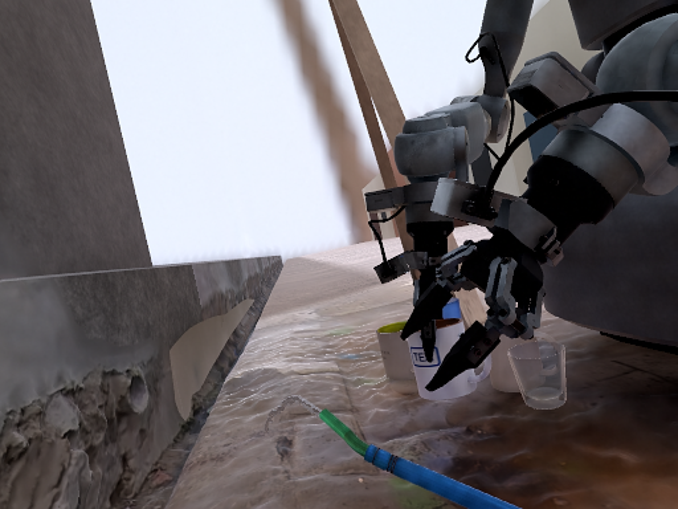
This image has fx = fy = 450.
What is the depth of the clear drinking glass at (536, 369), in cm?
66.5
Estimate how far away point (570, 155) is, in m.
0.333
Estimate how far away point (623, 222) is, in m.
0.578
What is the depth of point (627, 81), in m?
0.329
